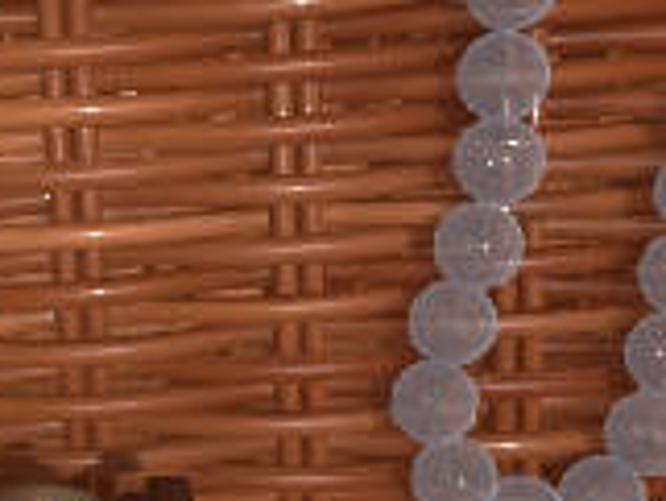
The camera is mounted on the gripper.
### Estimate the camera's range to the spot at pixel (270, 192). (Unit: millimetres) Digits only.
146

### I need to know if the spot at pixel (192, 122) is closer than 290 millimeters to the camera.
Yep.

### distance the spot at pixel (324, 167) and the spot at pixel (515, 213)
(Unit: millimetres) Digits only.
18

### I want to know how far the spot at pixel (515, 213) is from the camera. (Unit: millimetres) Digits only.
151

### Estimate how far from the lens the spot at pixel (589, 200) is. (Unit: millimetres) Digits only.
152

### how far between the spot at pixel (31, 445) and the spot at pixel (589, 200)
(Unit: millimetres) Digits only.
58

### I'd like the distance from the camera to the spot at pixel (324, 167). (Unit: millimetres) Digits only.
154

